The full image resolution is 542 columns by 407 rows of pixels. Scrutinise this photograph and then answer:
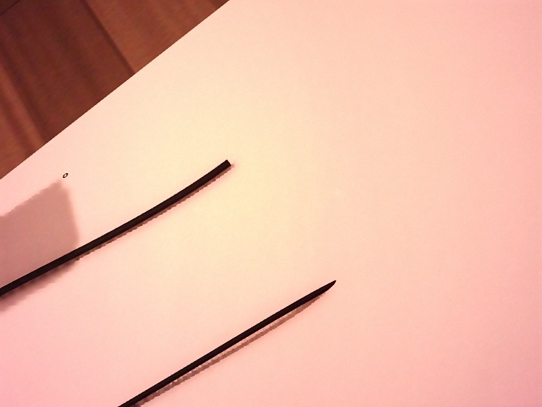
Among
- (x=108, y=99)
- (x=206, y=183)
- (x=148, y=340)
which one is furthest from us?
(x=108, y=99)

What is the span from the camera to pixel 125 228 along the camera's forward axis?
141.4cm

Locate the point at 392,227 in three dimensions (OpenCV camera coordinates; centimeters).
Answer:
(7.4, 1.4, 126.4)

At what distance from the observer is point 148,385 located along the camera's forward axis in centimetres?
128.6

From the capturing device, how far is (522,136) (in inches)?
49.51

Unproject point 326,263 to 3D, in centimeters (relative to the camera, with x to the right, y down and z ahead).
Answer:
(3.4, 3.7, 127.5)

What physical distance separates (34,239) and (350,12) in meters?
0.276

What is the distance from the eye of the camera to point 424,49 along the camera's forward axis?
1.377 m

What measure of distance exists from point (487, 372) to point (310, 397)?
0.384 feet

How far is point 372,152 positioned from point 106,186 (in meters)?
0.234

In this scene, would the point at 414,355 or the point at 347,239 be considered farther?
the point at 347,239

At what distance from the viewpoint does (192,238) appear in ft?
4.497

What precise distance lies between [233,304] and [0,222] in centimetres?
28.6

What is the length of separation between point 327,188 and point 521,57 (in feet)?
0.485

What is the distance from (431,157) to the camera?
4.236 ft

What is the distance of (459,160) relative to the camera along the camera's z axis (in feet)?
4.181

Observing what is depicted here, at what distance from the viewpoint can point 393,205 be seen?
127.8 centimetres

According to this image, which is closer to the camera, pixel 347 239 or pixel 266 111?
pixel 347 239

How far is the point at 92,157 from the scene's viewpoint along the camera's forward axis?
151.0 cm

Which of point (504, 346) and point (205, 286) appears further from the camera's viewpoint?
point (205, 286)

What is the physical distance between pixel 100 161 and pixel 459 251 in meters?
0.373

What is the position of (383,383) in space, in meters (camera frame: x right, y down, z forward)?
(0.063, 0.101, 1.171)

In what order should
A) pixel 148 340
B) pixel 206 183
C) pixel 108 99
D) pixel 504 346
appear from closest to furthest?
pixel 504 346
pixel 148 340
pixel 206 183
pixel 108 99
